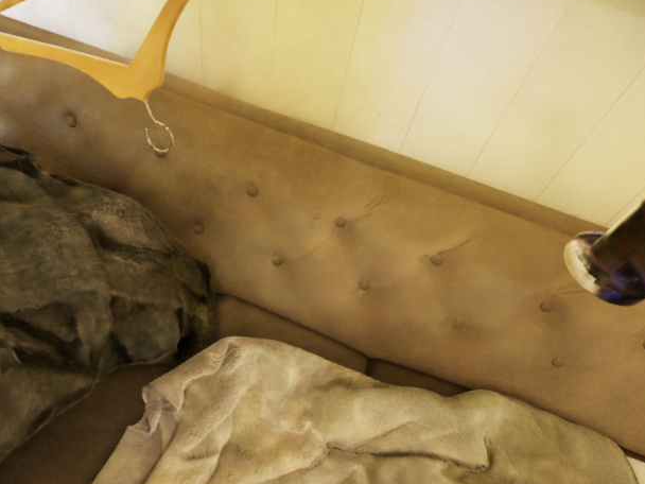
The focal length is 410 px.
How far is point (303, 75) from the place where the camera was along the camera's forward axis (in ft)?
2.225

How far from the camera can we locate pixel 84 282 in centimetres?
48.0

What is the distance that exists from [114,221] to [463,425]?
0.597m

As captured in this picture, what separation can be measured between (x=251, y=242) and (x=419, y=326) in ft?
1.045

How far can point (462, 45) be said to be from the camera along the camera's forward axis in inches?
22.65

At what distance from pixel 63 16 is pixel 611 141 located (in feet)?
3.107

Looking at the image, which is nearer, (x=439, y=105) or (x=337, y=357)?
(x=439, y=105)

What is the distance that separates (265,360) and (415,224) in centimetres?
31.0

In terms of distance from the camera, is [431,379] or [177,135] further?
[431,379]

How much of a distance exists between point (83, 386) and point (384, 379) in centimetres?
45.7

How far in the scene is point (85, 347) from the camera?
18.98 inches

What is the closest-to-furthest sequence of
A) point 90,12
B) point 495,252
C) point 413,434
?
1. point 413,434
2. point 495,252
3. point 90,12

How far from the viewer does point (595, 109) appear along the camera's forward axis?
23.04 inches

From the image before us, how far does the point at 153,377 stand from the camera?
0.632 meters

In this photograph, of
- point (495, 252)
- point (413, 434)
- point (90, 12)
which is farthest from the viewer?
point (90, 12)

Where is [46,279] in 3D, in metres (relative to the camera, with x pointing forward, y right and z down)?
(0.473, -0.321, 0.044)

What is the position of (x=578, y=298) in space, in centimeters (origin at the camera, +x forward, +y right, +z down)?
(63.0, 39.5, 8.7)

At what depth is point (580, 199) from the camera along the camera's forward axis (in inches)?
27.23

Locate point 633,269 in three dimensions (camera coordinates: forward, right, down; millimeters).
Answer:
(173, 132, 11)

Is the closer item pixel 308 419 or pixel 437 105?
pixel 308 419

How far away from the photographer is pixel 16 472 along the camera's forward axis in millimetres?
525

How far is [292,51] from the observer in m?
0.654

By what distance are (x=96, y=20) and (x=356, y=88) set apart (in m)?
0.483
